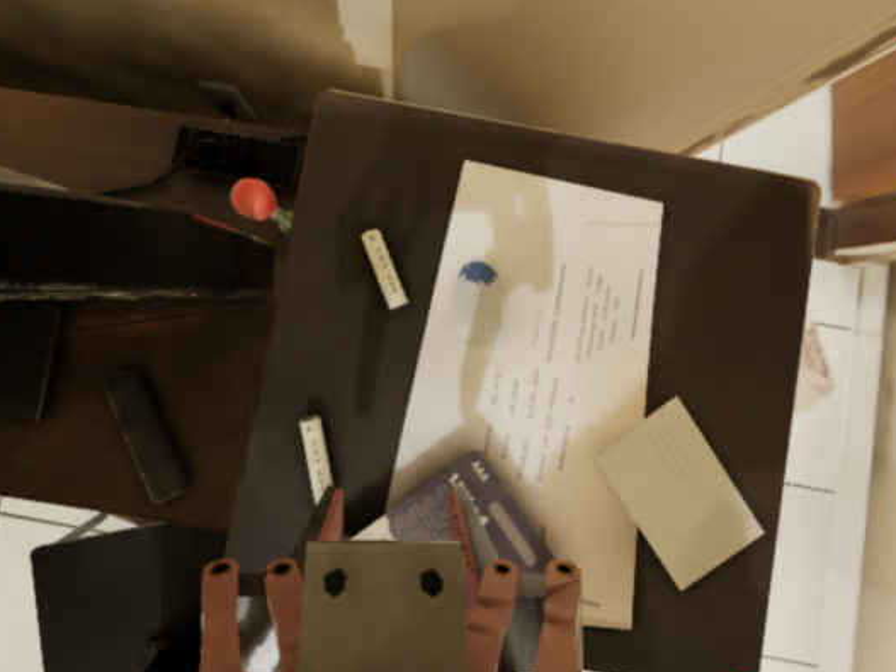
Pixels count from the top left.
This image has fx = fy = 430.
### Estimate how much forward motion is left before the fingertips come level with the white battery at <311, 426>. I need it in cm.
~2.8 centimetres.

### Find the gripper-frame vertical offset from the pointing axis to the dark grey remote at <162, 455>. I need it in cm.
Down 7.4 centimetres.

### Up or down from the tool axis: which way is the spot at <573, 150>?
Up.

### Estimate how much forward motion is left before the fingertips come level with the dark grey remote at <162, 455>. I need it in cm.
~24.6 centimetres.

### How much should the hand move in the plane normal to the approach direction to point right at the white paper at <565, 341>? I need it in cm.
Right 9.1 centimetres, up 7.0 centimetres.

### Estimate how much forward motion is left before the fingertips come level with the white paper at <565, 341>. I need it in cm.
~3.9 centimetres.

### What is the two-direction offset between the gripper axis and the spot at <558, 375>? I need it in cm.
Right 8.7 centimetres, up 5.2 centimetres.

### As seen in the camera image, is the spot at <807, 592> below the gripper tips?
Yes.

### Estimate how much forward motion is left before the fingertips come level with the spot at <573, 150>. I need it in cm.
~4.8 centimetres.

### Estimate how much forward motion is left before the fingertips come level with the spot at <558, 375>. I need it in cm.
~3.8 centimetres.

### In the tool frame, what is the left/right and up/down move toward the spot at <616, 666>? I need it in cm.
Right 11.4 centimetres, down 9.7 centimetres.

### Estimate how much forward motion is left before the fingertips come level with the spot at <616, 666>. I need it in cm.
~2.9 centimetres.

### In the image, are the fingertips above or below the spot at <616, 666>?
Above.

